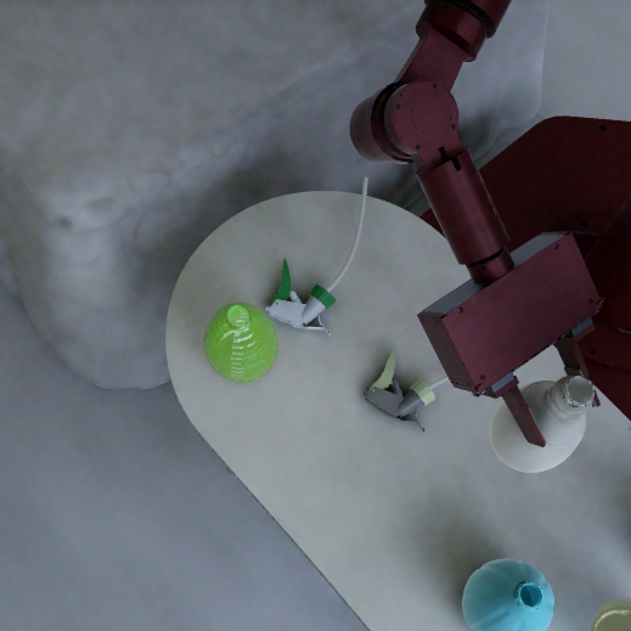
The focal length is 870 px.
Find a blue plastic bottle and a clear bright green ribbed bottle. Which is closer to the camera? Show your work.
Blue plastic bottle: at (510, 604), depth ≈ 83.7 cm
Clear bright green ribbed bottle: at (230, 337), depth ≈ 92.4 cm
Depths: 83.7 < 92.4
Closer to the camera: blue plastic bottle
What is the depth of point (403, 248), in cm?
110.5
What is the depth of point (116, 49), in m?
1.158
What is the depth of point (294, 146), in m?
1.242
